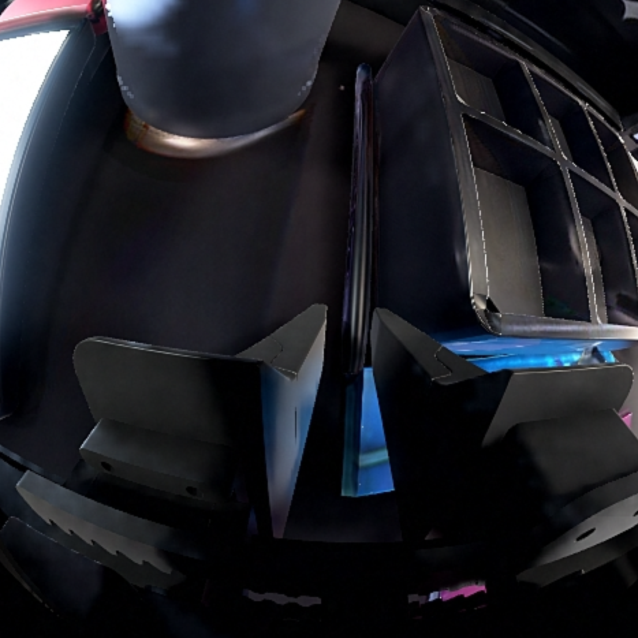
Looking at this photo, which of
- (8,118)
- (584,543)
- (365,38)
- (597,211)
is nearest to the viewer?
(584,543)

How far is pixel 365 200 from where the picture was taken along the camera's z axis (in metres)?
0.132

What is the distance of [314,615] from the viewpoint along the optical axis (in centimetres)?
3.9

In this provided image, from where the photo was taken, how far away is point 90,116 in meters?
0.111

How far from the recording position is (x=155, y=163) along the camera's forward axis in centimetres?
11.9

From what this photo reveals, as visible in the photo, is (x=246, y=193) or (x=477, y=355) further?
(x=477, y=355)

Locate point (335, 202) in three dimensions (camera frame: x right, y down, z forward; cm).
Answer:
(0.7, -5.0, 13.9)

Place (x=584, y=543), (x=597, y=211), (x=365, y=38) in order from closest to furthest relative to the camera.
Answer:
(x=584, y=543)
(x=597, y=211)
(x=365, y=38)

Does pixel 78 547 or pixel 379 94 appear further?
pixel 379 94

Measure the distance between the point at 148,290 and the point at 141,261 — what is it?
1.2cm

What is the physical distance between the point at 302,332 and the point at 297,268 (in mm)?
54

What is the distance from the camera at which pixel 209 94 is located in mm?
100

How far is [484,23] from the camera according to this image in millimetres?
106

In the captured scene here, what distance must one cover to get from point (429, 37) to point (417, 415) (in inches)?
5.41

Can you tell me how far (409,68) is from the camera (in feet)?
0.365

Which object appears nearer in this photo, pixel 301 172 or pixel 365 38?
pixel 301 172

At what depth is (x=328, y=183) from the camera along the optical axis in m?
0.140

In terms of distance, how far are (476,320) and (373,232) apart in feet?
0.245

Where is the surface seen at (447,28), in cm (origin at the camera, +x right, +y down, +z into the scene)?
(6.3, -13.8, 10.9)

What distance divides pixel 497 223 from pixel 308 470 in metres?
0.119

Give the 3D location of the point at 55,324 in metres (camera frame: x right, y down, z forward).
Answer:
(-0.100, 0.005, 0.100)

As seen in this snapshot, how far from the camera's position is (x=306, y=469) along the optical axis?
0.395 ft

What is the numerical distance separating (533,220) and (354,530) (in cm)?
15.0
